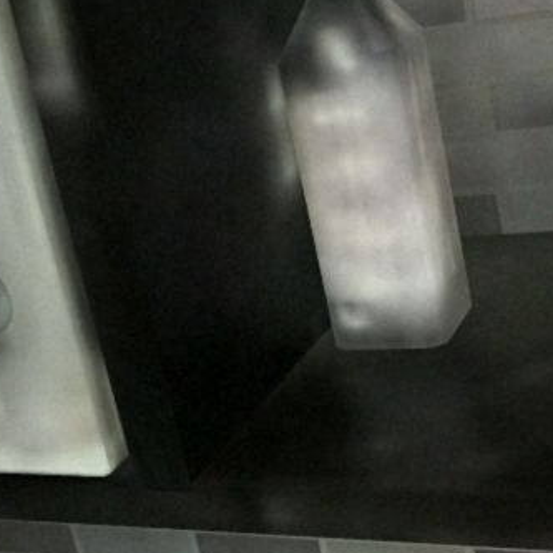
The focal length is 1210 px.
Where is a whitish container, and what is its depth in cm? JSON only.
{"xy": [329, 52], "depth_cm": 23.5}
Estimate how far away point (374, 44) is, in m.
0.232
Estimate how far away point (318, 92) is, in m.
0.238
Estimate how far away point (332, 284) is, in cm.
25.1
